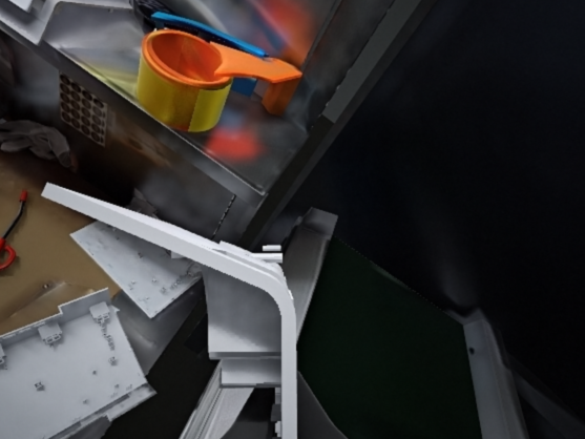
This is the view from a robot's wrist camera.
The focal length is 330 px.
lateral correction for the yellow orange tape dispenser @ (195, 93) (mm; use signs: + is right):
-78
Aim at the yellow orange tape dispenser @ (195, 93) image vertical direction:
up
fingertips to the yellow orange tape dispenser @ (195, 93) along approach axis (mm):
254
